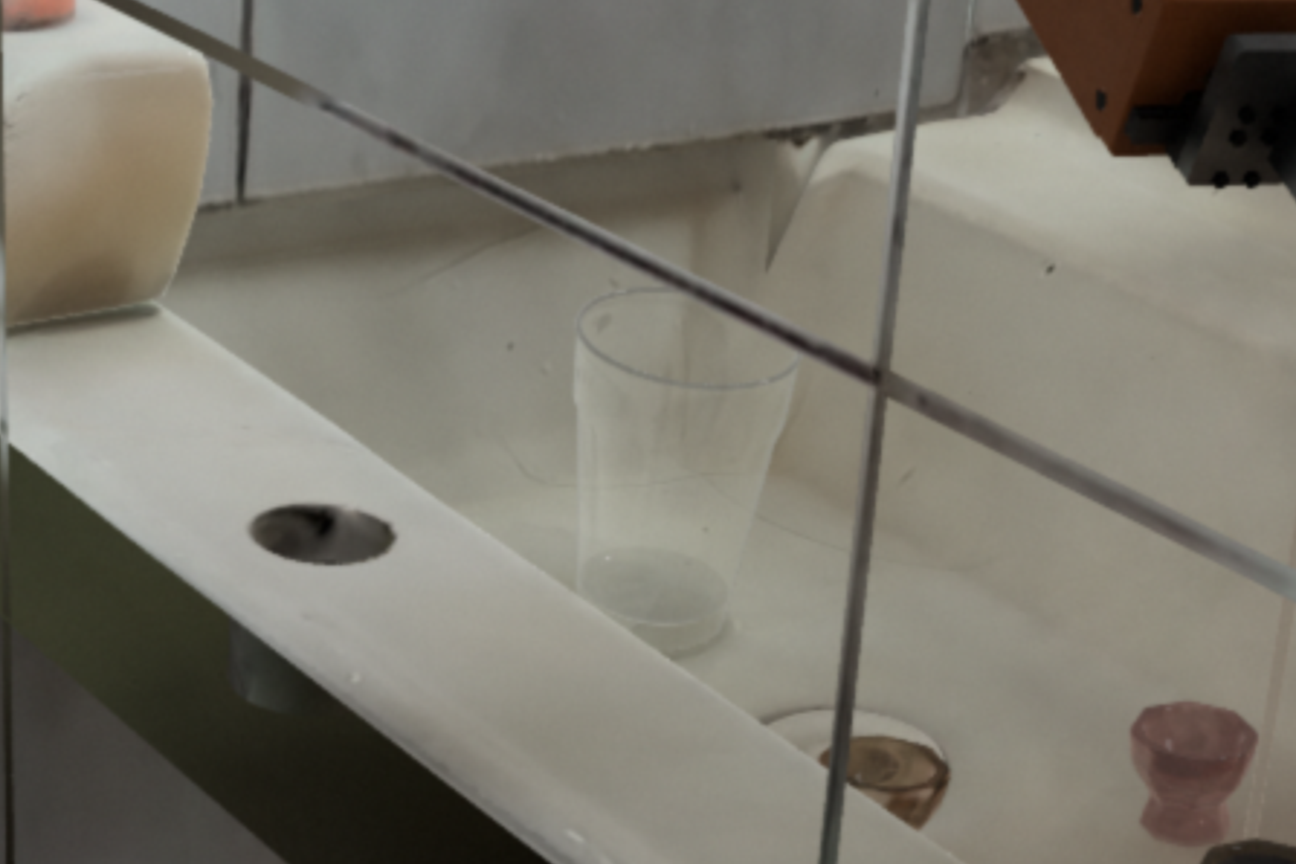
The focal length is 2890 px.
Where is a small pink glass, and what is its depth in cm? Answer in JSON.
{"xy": [1207, 755], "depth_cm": 80.1}
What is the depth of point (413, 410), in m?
0.97
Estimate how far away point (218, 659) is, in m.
0.72
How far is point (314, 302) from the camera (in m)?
0.95
